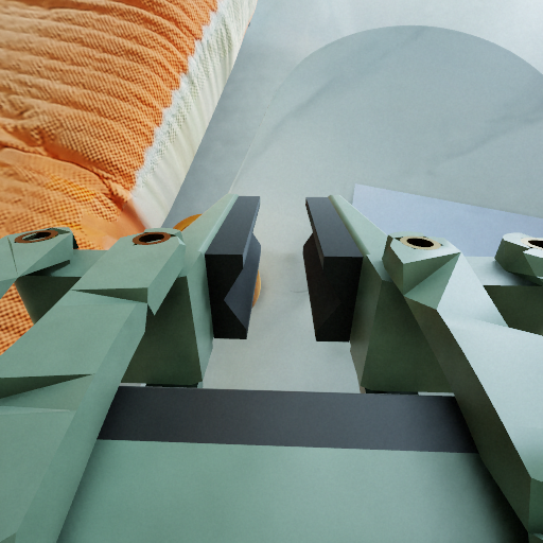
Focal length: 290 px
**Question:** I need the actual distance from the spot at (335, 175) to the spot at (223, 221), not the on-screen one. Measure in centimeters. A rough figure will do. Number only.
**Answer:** 41

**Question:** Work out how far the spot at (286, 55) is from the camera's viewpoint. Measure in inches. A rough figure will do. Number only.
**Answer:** 46

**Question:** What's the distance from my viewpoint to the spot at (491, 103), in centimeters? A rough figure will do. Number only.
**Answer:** 47

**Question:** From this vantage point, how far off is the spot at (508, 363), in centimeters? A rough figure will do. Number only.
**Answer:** 2

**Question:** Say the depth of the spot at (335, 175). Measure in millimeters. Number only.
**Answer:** 446

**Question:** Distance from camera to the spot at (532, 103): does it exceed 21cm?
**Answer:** Yep

